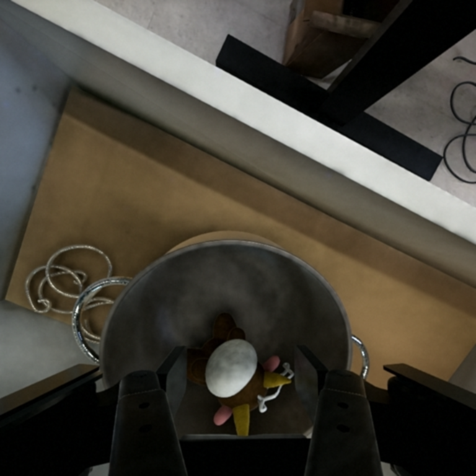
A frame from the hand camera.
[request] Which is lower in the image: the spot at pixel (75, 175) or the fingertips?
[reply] The fingertips.
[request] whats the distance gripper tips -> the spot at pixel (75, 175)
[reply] 0.148 metres.
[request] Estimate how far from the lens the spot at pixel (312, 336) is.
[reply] 0.155 metres.
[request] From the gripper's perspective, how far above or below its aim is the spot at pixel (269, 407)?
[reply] Down by 0.033 metres.
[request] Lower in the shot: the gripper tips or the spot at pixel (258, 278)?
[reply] The gripper tips.
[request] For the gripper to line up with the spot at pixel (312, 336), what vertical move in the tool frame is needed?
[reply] Up by 0.007 metres.
